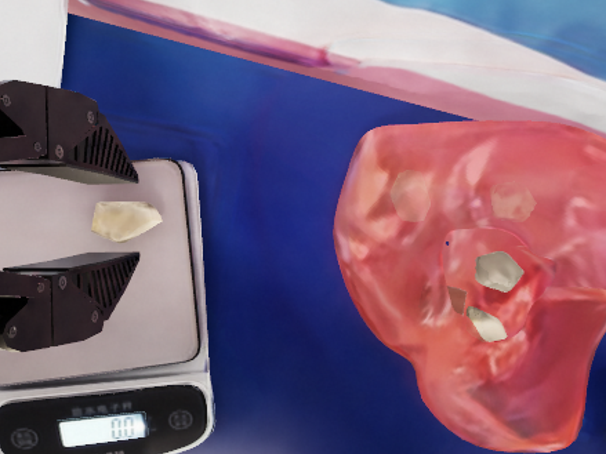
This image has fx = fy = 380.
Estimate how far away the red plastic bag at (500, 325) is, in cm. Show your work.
Actual span ~ 22.3 cm
Edges: (453, 433), (586, 131)
Span in the image = sqrt((586 - 453)**2 + (433 - 131)**2) = 330 px
Distance = focal length * actual span / span in the image = 380 * 22.3 / 330 = 25.7 cm
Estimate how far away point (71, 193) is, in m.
0.221
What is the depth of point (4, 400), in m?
0.232
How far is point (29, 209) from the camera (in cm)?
21.8
